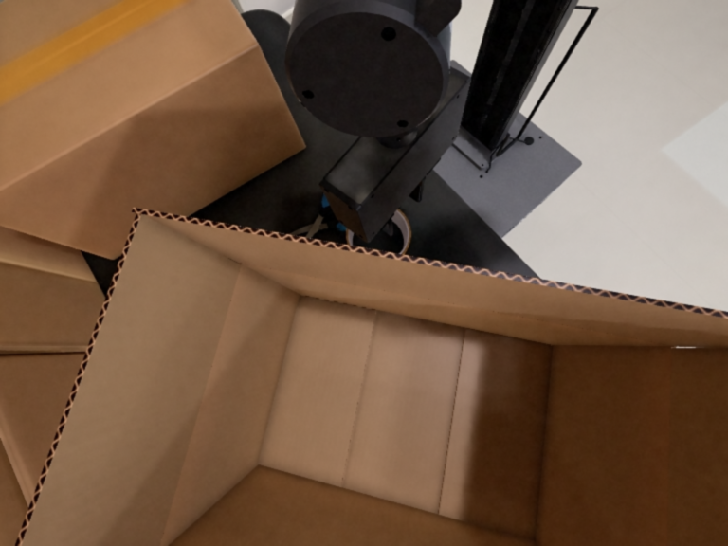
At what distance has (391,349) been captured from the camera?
0.447m

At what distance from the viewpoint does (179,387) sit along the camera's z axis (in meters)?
0.234

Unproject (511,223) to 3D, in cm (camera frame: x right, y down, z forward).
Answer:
(42.9, -14.5, 93.4)

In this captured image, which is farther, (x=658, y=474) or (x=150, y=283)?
(x=658, y=474)

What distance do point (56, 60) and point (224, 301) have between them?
35.9cm

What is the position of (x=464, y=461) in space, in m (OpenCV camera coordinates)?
(0.127, 0.238, 0.406)

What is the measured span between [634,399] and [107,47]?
2.075 ft

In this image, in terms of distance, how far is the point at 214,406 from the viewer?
0.951 feet

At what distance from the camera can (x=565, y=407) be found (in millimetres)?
371

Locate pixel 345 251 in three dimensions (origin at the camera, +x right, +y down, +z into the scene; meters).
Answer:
(-0.009, -0.011, 0.159)

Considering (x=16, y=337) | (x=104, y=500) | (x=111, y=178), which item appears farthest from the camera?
(x=111, y=178)

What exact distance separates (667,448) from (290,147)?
1.770 ft

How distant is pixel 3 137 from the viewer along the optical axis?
1.131 feet

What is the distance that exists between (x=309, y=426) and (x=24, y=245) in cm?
44.9

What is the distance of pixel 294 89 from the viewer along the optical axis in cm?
12.3

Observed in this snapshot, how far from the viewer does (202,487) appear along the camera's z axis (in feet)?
0.968

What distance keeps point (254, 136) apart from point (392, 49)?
0.401m

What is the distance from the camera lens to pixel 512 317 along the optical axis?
26.7 centimetres

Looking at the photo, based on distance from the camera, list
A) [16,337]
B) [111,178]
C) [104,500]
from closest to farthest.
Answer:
[104,500] < [16,337] < [111,178]

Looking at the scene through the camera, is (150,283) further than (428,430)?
No

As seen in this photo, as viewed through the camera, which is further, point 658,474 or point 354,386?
point 354,386

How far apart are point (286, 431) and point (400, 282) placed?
1.079 ft

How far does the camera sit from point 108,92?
0.344 metres
